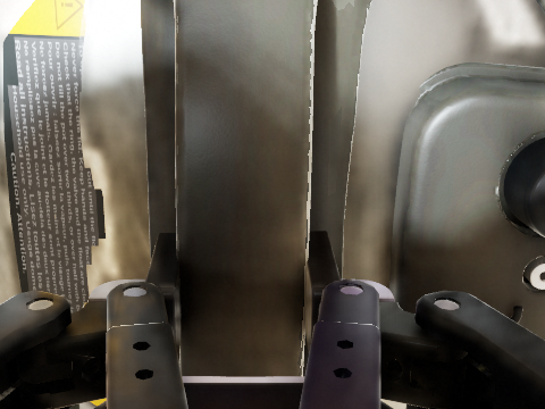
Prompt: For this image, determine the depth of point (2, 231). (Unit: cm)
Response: 22.6cm

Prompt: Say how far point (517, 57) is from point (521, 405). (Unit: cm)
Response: 12.3cm

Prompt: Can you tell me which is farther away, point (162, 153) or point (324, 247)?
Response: Point (162, 153)

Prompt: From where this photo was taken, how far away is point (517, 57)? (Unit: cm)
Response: 21.3cm

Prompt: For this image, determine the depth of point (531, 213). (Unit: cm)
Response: 19.9cm

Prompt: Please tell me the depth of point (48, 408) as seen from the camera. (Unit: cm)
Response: 14.3cm

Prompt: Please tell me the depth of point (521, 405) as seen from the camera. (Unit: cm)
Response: 12.3cm

